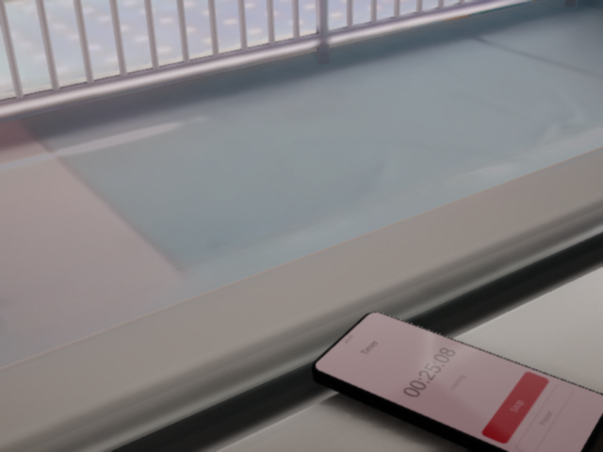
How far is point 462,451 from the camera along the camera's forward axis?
437 mm

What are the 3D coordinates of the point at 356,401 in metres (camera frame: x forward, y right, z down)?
(0.475, 0.032, 0.101)

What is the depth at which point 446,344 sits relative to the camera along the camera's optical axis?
0.504m

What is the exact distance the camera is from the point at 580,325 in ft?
1.753

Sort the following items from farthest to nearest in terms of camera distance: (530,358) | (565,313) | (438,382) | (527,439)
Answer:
1. (565,313)
2. (530,358)
3. (438,382)
4. (527,439)

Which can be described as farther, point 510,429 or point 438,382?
point 438,382

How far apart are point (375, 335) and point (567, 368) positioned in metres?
0.117

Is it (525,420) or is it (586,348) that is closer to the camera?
(525,420)

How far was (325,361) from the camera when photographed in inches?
19.39

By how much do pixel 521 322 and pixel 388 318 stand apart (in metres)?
0.089

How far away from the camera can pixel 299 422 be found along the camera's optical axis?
0.461 meters

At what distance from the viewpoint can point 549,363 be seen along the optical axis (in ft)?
1.642

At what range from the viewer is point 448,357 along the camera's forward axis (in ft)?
1.616

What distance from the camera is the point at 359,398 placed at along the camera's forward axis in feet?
1.545

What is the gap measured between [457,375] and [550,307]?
11.2 centimetres

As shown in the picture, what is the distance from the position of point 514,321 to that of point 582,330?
0.139ft

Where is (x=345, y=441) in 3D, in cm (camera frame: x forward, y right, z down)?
(44.6, 2.4, 11.7)
